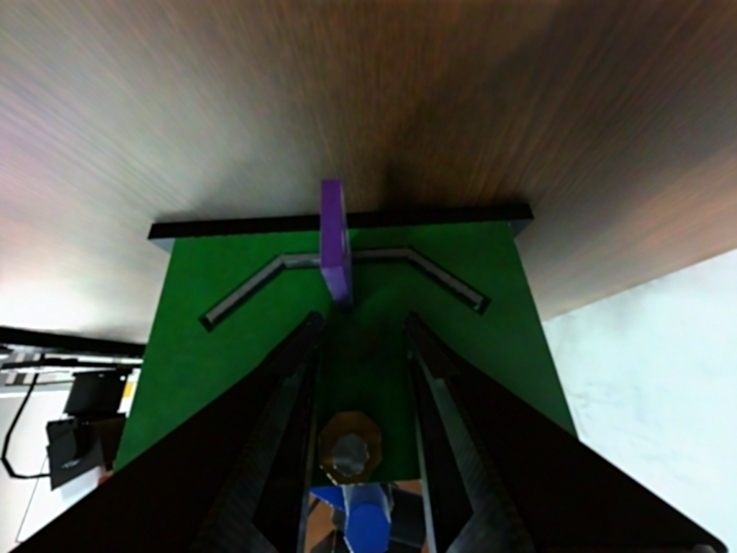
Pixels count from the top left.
Q1. Is the distance from the camera to the spot at pixel 428,523 greater than the distance to the spot at pixel 114,232?
A) Yes
B) No
A1. B

Q2. checking depth order, the spot at pixel 303,513 or the spot at pixel 584,318 nearer the camera?
A) the spot at pixel 303,513
B) the spot at pixel 584,318
A2. A

Q3. How far into the scene is the spot at pixel 50,370, counting from the camera?
A) 16.9 centimeters
B) 70.6 centimeters
C) 144.1 centimeters
D) 34.5 centimeters
A3. D

